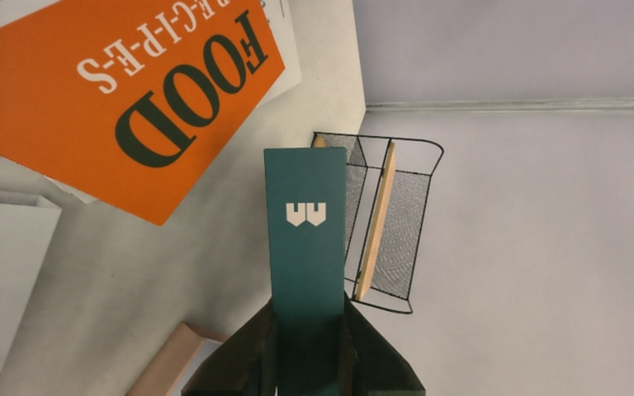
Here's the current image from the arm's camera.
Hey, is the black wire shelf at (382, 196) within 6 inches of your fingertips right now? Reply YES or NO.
NO.
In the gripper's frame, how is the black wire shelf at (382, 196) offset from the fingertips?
Right: 4.8 inches, then up: 2.6 inches, then forward: 8.2 inches.
